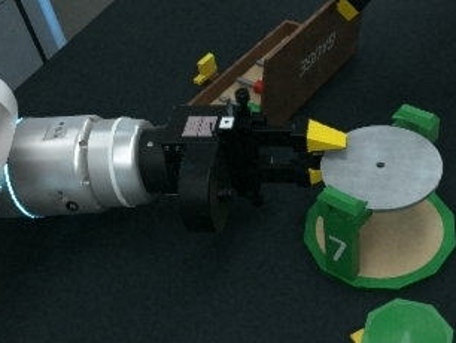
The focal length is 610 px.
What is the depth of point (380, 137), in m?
0.583
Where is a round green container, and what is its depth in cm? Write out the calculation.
Position in the image: (377, 267)
Opposite edges: (304, 235), (455, 246)
Size in the image = √((455 - 304)² + (246 - 235)²) = 151 px
Real size ≈ 15.0 cm
Depth = focal length × real size / size in the image = 610 × 15.0 / 151 = 60.6 cm
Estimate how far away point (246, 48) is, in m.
0.879
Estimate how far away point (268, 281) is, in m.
0.609
